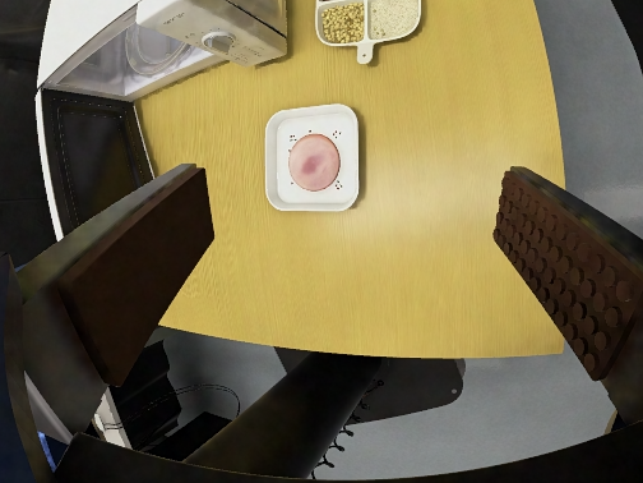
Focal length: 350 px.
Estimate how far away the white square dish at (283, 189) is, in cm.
51.2
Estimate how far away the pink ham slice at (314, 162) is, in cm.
52.2
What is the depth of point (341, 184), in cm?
50.9
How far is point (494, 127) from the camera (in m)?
0.440
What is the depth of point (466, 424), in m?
1.157
